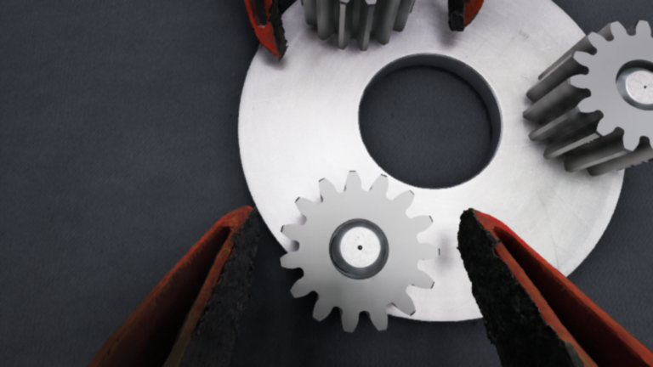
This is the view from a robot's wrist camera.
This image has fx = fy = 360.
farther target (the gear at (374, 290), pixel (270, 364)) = pixel (270, 364)
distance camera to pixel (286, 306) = 0.122 meters
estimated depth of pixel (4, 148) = 0.135 meters
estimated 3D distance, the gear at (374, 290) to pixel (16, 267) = 0.126 meters
